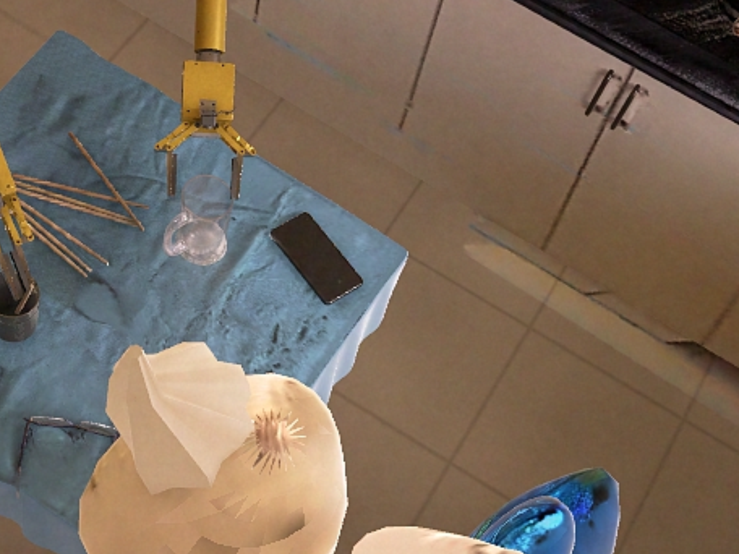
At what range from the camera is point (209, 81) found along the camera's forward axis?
2.198m

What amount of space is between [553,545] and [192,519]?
3.014 feet

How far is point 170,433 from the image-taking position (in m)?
1.213

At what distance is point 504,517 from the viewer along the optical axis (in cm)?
218.2

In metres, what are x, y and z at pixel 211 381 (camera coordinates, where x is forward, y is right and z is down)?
(1.276, -0.148, 0.098)

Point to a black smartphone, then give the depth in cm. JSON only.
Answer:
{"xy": [305, 237], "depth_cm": 229.5}

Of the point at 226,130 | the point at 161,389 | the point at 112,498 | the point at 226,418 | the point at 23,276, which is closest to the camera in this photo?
the point at 161,389

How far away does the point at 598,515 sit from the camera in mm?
2325

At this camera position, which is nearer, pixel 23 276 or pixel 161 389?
pixel 161 389

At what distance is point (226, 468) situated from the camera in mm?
1335

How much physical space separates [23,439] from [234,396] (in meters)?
0.819

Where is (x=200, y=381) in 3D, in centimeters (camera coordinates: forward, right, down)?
(125.4, -15.6, 9.6)

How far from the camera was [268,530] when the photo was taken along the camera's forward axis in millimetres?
1361

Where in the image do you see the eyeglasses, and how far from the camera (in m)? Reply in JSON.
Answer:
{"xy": [54, 423], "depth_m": 2.052}

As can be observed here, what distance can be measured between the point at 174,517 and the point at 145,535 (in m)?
0.040

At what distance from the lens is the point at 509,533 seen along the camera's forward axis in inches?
83.60

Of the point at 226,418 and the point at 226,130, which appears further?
the point at 226,130

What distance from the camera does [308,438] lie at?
1.353 m

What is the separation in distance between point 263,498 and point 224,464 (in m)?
0.050

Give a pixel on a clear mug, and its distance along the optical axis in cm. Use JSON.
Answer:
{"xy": [208, 242], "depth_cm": 218.6}
